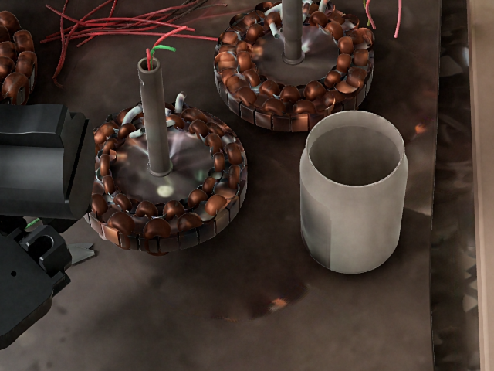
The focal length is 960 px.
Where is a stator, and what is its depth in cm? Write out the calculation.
Pixel: (275, 69)
Edge pixels: (214, 66), (373, 66)
Apparent span = 373 - 214 = 159 px
Real span ≈ 13.5 cm
Distance = focal length × real span / apparent span = 960 × 13.5 / 159 = 81.5 cm
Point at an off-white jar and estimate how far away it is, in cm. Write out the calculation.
Pixel: (336, 212)
Edge pixels: (354, 110), (354, 273)
Apparent span = 273 - 110 = 163 px
Real span ≈ 12.5 cm
Distance = focal length × real span / apparent span = 960 × 12.5 / 163 = 73.6 cm
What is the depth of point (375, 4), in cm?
90.9
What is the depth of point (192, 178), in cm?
75.1
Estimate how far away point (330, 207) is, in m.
0.669
